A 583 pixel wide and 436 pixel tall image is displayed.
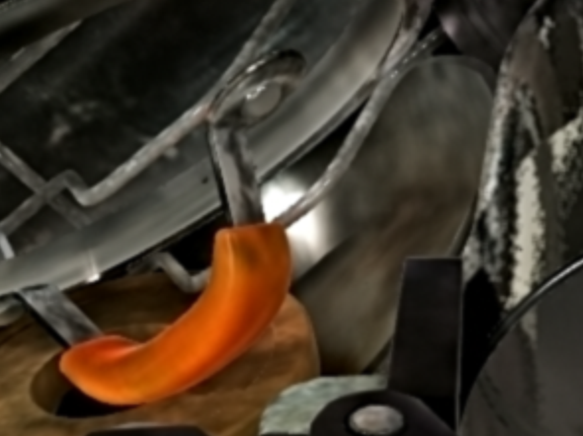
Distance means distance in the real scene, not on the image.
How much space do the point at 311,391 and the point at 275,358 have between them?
0.456 feet

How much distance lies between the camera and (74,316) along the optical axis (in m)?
0.268

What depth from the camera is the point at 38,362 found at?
29.6 cm

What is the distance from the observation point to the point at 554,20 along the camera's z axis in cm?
19.7

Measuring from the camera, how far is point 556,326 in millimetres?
208

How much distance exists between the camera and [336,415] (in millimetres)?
119

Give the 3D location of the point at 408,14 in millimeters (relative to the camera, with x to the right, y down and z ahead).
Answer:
(23, -41, 267)

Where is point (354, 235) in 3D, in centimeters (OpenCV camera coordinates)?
(1.5, 0.4, 32.2)

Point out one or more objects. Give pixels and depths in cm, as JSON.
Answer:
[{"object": "glass lid", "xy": [125, 58], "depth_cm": 20.8}]

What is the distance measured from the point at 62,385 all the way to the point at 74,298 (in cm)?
2.6

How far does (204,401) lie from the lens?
0.871 ft

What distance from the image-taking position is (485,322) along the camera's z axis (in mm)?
143

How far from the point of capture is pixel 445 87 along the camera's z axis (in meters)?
0.287
